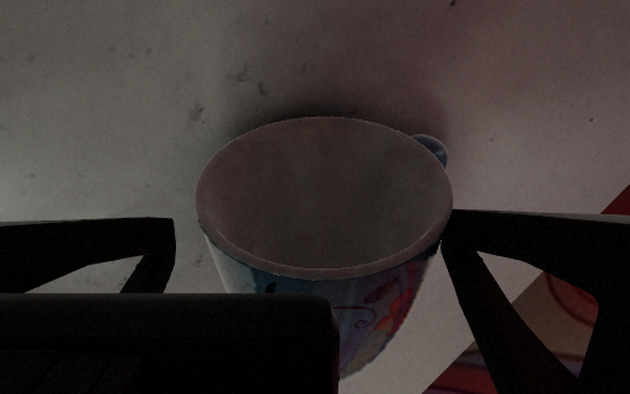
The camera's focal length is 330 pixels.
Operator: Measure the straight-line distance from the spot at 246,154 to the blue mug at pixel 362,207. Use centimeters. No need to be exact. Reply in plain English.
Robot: Roughly 6 centimetres in a straight line.
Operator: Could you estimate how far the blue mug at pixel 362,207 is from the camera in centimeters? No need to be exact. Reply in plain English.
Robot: Its depth is about 16 centimetres.
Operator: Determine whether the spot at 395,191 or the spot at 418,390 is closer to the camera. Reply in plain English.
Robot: Closer: the spot at 395,191
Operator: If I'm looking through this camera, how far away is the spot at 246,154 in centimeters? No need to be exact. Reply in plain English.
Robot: Approximately 13 centimetres.
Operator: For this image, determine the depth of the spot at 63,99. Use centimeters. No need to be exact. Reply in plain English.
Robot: Depth: 12 centimetres.
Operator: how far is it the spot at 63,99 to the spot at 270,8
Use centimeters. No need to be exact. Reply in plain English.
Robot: I get 8 centimetres.
